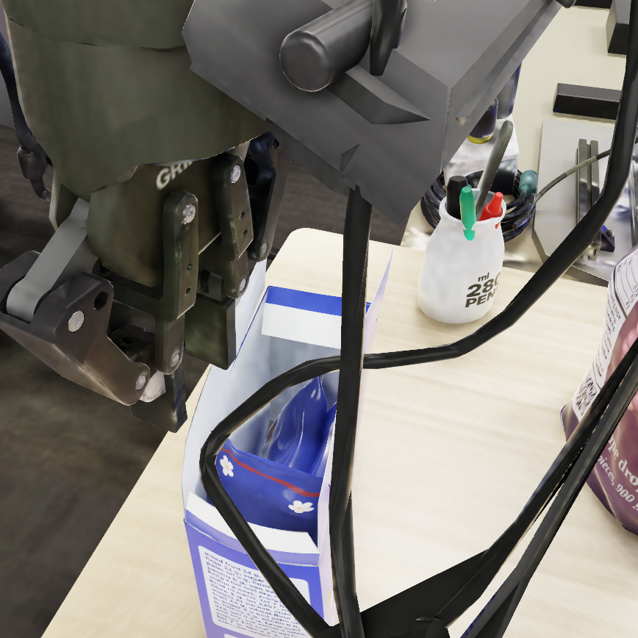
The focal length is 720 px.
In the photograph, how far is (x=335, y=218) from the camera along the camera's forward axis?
7.330 ft

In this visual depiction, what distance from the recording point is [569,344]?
0.597 meters

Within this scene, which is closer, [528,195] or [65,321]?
[65,321]

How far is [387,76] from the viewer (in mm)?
111

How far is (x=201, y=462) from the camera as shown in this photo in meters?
0.188

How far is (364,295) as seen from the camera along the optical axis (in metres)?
0.136

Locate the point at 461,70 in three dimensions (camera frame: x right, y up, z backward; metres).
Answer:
(0.023, 0.039, -0.114)

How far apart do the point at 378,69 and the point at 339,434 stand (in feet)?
0.239

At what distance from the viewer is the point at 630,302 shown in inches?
17.71

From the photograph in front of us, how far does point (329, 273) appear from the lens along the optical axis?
2.175 feet

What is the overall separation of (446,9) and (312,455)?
33.7 centimetres

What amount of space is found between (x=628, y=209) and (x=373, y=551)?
1.859 ft

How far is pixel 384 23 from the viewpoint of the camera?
0.110 meters

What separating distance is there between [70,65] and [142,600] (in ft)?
1.158

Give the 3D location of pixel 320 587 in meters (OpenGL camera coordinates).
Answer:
(0.001, -0.118, -0.318)

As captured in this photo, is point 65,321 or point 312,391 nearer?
point 65,321

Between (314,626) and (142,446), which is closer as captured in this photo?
(314,626)
